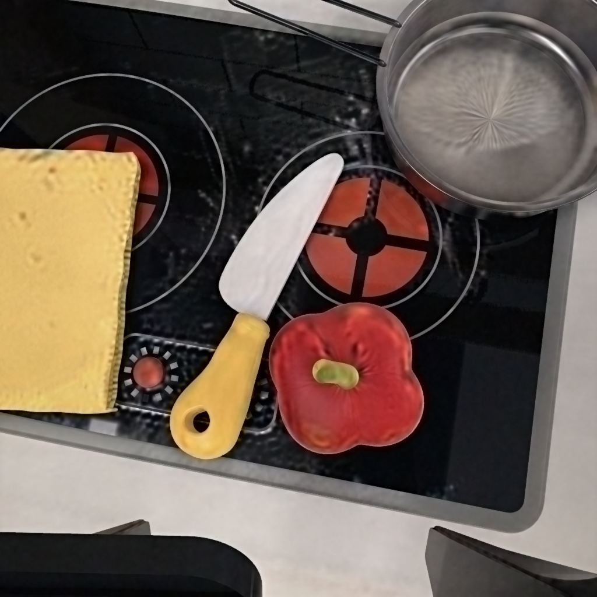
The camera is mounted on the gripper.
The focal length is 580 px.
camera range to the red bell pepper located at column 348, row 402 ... 172mm
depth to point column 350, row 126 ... 243mm
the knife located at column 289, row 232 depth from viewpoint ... 231mm
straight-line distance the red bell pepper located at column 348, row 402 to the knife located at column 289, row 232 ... 85mm
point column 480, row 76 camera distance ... 242mm
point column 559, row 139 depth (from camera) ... 236mm
